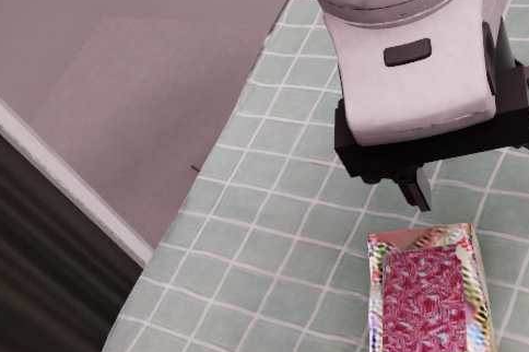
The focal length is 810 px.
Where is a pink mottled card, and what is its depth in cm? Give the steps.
Position in the image: (420, 277)
Edge pixels: (382, 304), (464, 299)
Size in the image = √((464 - 382)² + (304 - 299)²) = 82 px
Real size ≈ 5.6 cm
Depth = focal length · real size / size in the image = 810 · 5.6 / 82 = 55.3 cm
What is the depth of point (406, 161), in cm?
39.3
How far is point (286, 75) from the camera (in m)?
0.790
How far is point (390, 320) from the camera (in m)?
0.562
